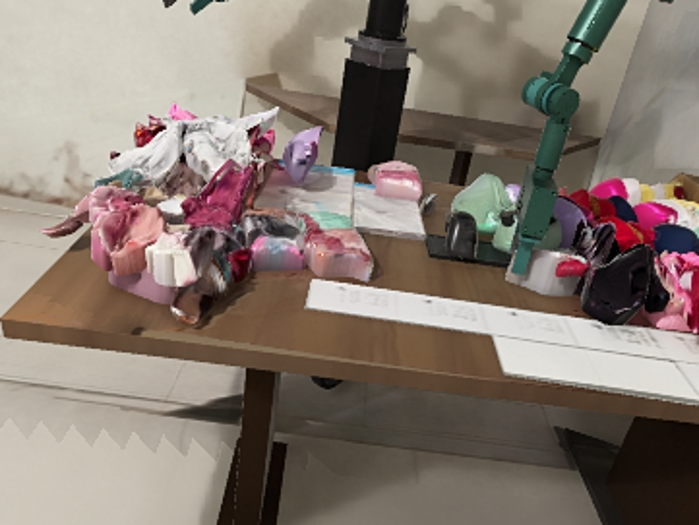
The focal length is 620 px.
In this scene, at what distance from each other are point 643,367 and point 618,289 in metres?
0.158

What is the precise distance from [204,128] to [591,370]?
2.762 ft

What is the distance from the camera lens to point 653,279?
42.97 inches

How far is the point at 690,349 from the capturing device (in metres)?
1.052

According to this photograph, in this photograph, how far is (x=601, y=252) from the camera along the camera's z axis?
1187 millimetres

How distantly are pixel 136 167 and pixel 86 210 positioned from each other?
0.204 m

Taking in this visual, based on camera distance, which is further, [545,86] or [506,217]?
[506,217]

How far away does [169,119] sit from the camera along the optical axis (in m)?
1.371

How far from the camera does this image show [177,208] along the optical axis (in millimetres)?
1010

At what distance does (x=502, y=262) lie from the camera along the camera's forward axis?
1.244 meters

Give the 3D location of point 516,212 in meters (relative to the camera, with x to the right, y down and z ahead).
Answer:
(0.307, -0.093, 1.146)

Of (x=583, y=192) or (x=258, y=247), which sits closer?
(x=258, y=247)

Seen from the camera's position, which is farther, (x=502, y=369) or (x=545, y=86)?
(x=545, y=86)

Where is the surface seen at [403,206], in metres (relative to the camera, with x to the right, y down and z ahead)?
(0.127, -0.132, 1.465)

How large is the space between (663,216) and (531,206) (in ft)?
1.674

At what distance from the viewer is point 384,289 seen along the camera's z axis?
3.564 ft

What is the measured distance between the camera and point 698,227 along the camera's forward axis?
1.383m
